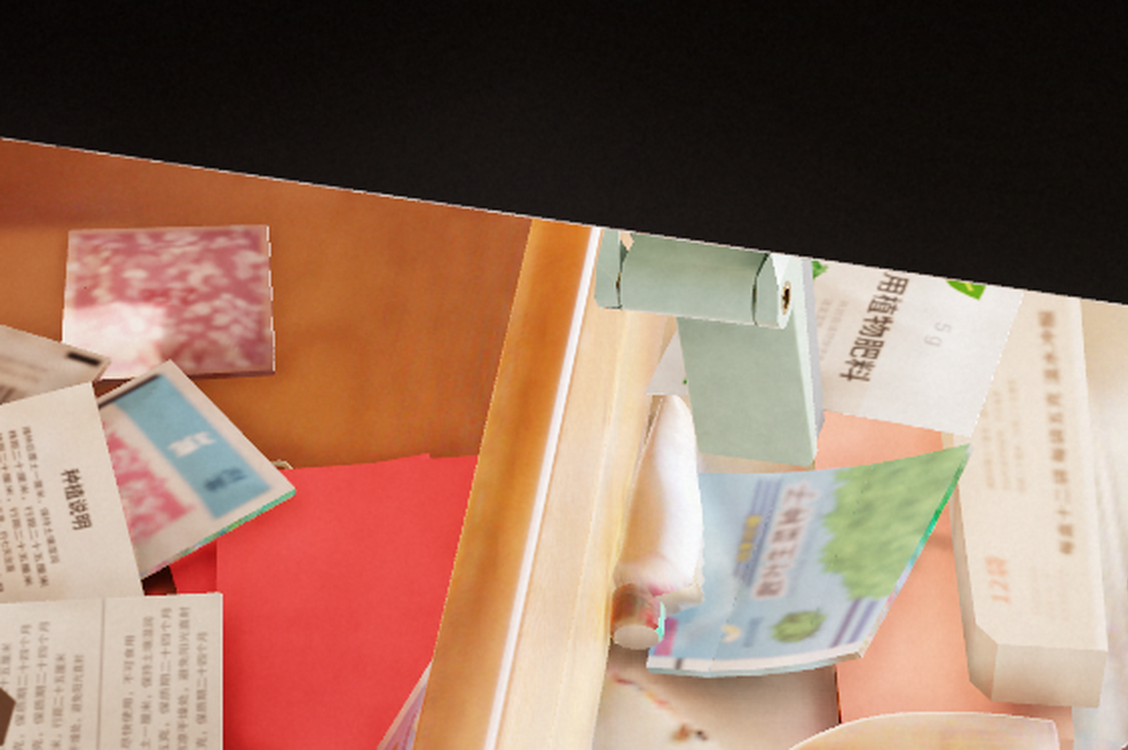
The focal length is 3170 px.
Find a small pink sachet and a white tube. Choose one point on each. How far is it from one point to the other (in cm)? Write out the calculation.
Small pink sachet: pixel (179, 277), depth ≈ 82.6 cm
White tube: pixel (661, 540), depth ≈ 75.9 cm
Gap across the image ≈ 14.0 cm
Depth gap = 82.6 - 75.9 = 6.7 cm
Total distance = sqrt(gap across the image^2 + depth gap^2) = sqrt(14.0^2 + 6.7^2) = 15.5 cm
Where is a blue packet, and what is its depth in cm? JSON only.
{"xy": [819, 574], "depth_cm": 75.0}
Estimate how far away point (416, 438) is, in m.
0.786
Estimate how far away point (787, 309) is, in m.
0.543
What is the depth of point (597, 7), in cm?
24.8
